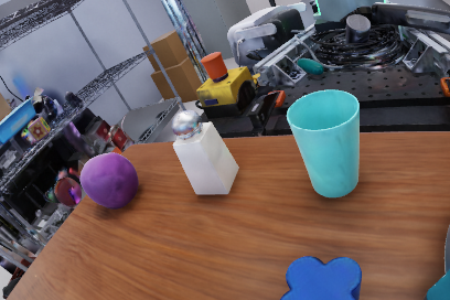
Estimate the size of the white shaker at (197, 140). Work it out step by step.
Physical size ≈ 8.0 cm
Edges: (182, 111), (224, 193)
Apparent size = √((224 − 182)² + (193 − 111)²) = 92 px
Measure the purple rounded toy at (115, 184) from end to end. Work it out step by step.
Physical size ≈ 6.5 cm
Edges: (90, 159), (131, 200)
Apparent size = √((131 − 90)² + (200 − 159)²) = 58 px
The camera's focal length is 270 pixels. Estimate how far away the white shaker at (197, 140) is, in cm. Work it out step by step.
Depth = focal length × physical size / apparent size = 270 × 8.0 / 92 = 23.5 cm
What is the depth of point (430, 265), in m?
0.111
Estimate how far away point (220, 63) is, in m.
0.422
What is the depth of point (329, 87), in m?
0.367
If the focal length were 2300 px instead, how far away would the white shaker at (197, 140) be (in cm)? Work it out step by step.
Depth = focal length × physical size / apparent size = 2300 × 8.0 / 92 = 200.0 cm
